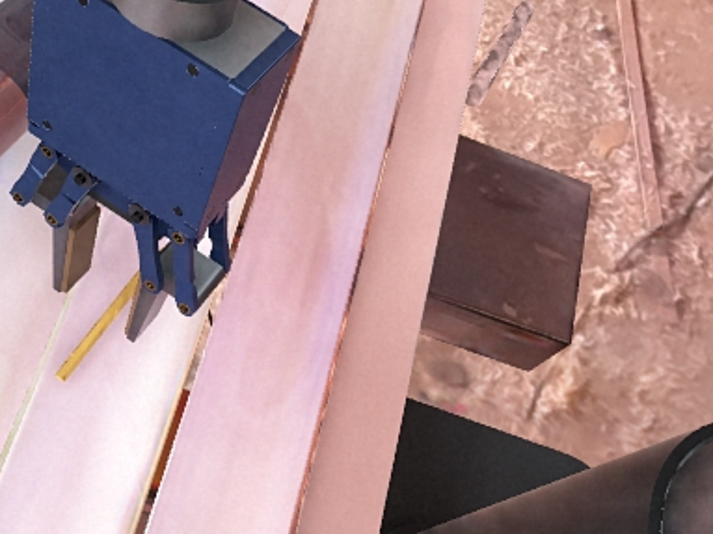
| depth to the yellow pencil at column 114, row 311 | 42.5 cm. |
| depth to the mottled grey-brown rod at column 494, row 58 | 72.8 cm. |
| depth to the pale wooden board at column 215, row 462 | 41.8 cm. |
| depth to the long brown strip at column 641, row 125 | 191.6 cm. |
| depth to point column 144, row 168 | 30.2 cm. |
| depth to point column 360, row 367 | 46.7 cm. |
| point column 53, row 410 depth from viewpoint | 40.3 cm. |
